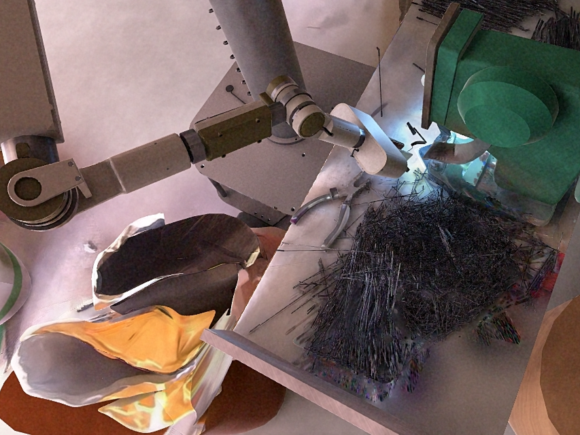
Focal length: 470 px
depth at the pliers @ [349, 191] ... 94.9 cm.
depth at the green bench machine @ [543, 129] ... 61.1 cm.
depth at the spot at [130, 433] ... 110.8 cm.
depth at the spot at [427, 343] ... 81.3 cm.
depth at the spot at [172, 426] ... 107.9 cm.
